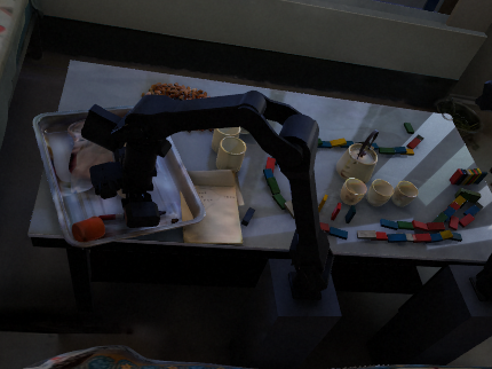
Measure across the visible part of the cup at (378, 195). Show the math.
True span ≈ 7.2 cm
Edges: (373, 206), (386, 181)
Span in pixels = √((386 - 373)² + (206 - 181)²) = 28 px
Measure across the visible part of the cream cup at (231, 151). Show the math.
True span ≈ 8.1 cm
Edges: (228, 169), (234, 137)
Span in pixels = √((234 - 228)² + (169 - 137)²) = 33 px
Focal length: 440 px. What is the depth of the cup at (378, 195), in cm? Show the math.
Distance from the camera = focal length · true span / span in pixels = 440 · 7.2 / 28 = 113.1 cm
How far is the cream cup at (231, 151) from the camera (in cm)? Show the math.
Distance from the camera = focal length · true span / span in pixels = 440 · 8.1 / 33 = 108.0 cm
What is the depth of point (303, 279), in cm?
85.6
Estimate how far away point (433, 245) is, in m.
1.105
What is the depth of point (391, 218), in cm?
113.0
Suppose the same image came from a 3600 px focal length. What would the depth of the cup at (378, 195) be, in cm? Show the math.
Distance from the camera = focal length · true span / span in pixels = 3600 · 7.2 / 28 = 925.7 cm
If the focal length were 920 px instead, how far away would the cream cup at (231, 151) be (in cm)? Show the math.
Distance from the camera = focal length · true span / span in pixels = 920 · 8.1 / 33 = 225.8 cm
